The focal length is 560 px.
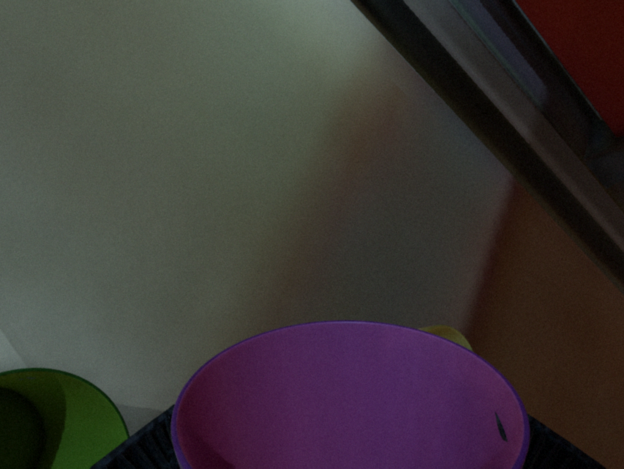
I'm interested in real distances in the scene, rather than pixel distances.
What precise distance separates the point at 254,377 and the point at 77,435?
0.13 meters

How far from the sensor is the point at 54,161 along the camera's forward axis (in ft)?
0.94

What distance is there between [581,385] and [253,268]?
42.6cm

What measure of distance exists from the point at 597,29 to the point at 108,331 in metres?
0.43

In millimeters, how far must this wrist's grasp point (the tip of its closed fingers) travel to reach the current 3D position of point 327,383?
14

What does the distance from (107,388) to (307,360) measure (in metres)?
0.17

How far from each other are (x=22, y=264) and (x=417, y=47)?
0.36m

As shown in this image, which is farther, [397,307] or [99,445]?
[397,307]

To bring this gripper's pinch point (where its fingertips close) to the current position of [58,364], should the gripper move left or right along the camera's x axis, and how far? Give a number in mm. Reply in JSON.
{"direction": "left", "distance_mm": 132}

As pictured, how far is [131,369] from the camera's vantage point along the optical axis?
298mm

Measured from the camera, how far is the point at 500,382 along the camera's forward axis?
0.13 m

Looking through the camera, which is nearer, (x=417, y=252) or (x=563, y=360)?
(x=417, y=252)

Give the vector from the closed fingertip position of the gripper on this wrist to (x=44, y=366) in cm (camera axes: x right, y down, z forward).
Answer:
(-13.7, 1.6, 12.4)

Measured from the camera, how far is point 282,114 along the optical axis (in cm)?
38.4

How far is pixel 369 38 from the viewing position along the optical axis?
1.482 ft

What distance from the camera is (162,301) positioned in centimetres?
31.4

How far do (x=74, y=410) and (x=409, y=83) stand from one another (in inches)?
14.29

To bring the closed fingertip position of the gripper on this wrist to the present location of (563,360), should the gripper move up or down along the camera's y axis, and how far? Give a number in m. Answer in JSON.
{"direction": "down", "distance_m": 0.083}

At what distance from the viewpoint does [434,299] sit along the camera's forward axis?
0.46 metres

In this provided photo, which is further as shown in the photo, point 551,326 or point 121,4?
point 551,326

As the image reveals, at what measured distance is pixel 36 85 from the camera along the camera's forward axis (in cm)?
28.7

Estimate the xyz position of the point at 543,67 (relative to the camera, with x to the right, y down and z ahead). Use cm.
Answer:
(21.7, -15.6, 52.3)

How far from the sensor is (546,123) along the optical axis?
0.53 metres

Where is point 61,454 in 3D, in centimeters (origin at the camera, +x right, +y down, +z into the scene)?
(-11.1, 9.7, 24.9)

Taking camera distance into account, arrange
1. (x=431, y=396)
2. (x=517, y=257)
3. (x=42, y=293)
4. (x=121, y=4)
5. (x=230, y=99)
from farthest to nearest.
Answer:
(x=517, y=257), (x=230, y=99), (x=121, y=4), (x=42, y=293), (x=431, y=396)

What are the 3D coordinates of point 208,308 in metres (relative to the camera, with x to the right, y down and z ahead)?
(-0.061, 0.044, 0.331)

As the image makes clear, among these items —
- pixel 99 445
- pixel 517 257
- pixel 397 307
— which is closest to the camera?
pixel 99 445
